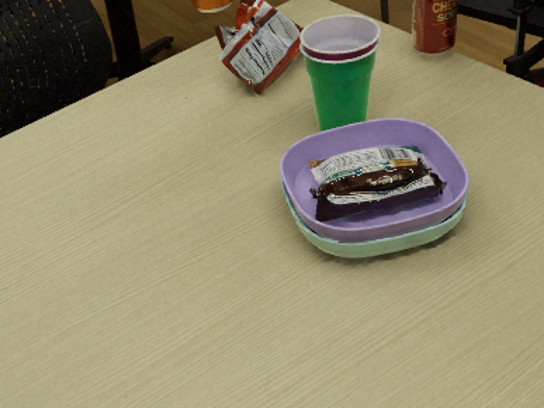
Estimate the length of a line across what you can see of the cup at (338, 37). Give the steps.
Physical size ≈ 9.3 cm
Edge pixels: (299, 37), (379, 37)
Size in the image = 379 - 299 = 80 px
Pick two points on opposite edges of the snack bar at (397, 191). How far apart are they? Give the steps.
Physical size ≈ 13.8 cm
Edge pixels: (316, 208), (447, 182)
Size in the image = sqrt((447 - 316)^2 + (208 - 182)^2) = 134 px
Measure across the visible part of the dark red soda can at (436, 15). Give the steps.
Physical size ≈ 5.5 cm
Edge pixels: (413, 14), (456, 16)
Size in the image = sqrt((456 - 413)^2 + (16 - 14)^2) = 43 px
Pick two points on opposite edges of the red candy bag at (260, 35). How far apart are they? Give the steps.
Physical size ≈ 11.0 cm
Edge pixels: (232, 72), (279, 12)
Size in the image = sqrt((279 - 232)^2 + (72 - 12)^2) = 76 px
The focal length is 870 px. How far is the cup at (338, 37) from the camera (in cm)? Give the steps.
Depth = focal length * physical size / size in the image = 870 * 9.3 / 80 = 101.1 cm
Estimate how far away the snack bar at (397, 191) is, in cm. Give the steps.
Depth = focal length * physical size / size in the image = 870 * 13.8 / 134 = 89.6 cm
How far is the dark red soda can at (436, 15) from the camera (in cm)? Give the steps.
Depth = focal length * physical size / size in the image = 870 * 5.5 / 43 = 111.3 cm
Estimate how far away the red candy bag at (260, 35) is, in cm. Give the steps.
Depth = focal length * physical size / size in the image = 870 * 11.0 / 76 = 125.9 cm
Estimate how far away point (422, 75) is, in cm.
115.8
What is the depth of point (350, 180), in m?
0.925
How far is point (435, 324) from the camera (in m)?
0.829
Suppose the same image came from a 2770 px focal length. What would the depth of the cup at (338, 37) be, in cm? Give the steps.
Depth = focal length * physical size / size in the image = 2770 * 9.3 / 80 = 322.0 cm
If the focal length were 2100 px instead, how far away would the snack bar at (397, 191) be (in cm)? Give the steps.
Depth = focal length * physical size / size in the image = 2100 * 13.8 / 134 = 216.3 cm
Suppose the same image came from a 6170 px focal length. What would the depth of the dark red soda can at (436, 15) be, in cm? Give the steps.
Depth = focal length * physical size / size in the image = 6170 * 5.5 / 43 = 789.2 cm
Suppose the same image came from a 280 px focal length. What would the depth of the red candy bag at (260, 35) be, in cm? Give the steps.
Depth = focal length * physical size / size in the image = 280 * 11.0 / 76 = 40.5 cm
